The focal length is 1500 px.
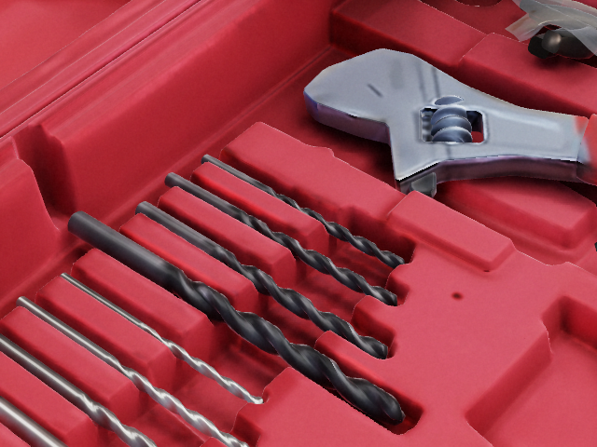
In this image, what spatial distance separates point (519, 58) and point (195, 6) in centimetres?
9.2

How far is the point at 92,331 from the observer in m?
0.358

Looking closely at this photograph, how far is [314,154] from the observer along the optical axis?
0.402 m

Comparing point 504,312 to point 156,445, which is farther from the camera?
point 504,312

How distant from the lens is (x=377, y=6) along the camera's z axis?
1.482 ft

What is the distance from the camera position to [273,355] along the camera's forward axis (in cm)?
36.3

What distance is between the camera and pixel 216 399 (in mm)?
357

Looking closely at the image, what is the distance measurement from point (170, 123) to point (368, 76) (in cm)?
5.8

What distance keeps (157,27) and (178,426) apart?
120 millimetres

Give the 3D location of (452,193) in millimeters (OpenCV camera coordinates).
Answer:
(42, -8, 405)

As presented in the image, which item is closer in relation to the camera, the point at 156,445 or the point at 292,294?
the point at 156,445

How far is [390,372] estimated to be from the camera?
343mm

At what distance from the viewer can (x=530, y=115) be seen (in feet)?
1.322

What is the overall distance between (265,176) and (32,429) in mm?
99

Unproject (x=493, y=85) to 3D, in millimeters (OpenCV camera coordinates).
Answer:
(55, -39, 423)

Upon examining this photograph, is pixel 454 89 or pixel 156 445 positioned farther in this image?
pixel 454 89

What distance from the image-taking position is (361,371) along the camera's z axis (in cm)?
34.5
